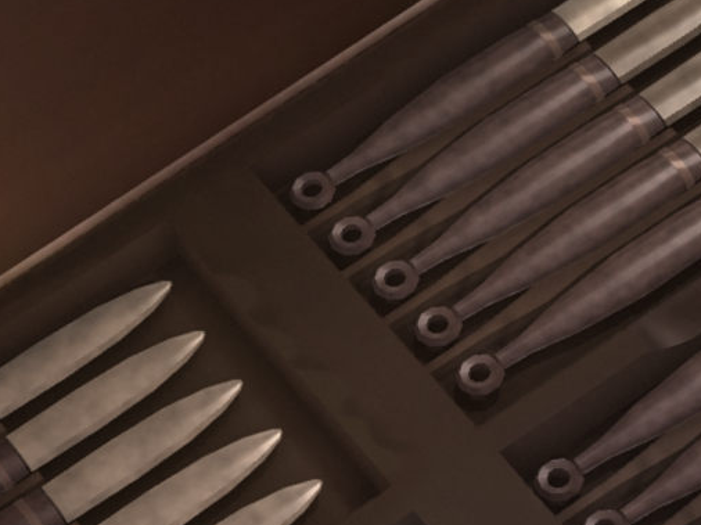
The range from the camera to the knife at (459, 172) is 59.0 cm.
In camera coordinates, the spot at pixel (340, 495) has a depth of 56.4 cm.
The spot at pixel (491, 126) appears at a camera distance of 59.3 cm.
